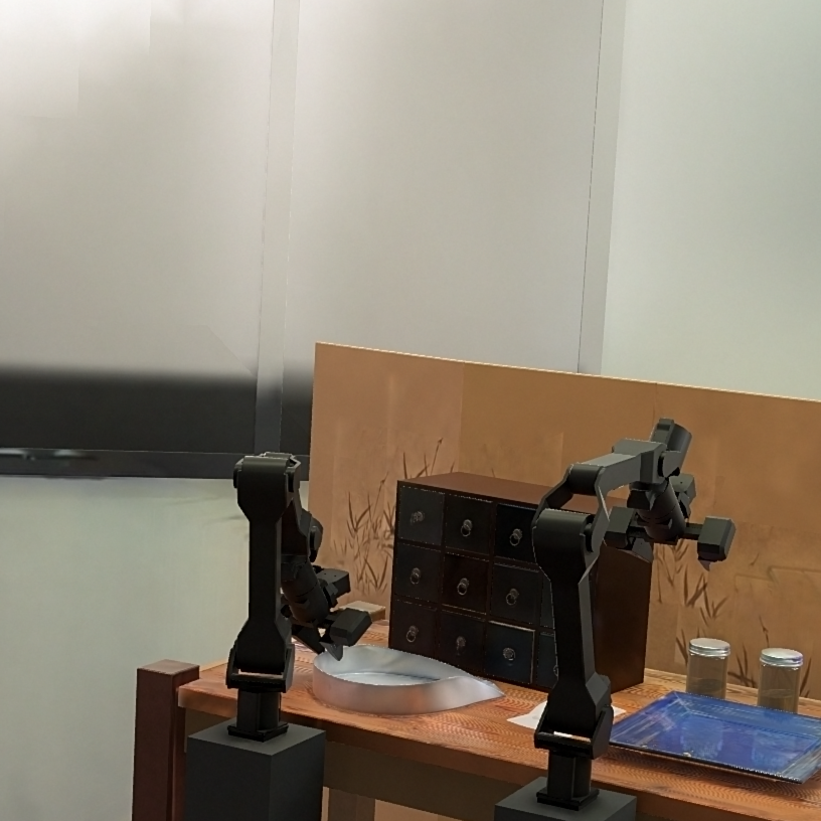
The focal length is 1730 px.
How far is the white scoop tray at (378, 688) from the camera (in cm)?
272.0
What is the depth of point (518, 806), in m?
2.218
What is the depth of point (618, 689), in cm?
278.6
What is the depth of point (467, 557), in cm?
281.9
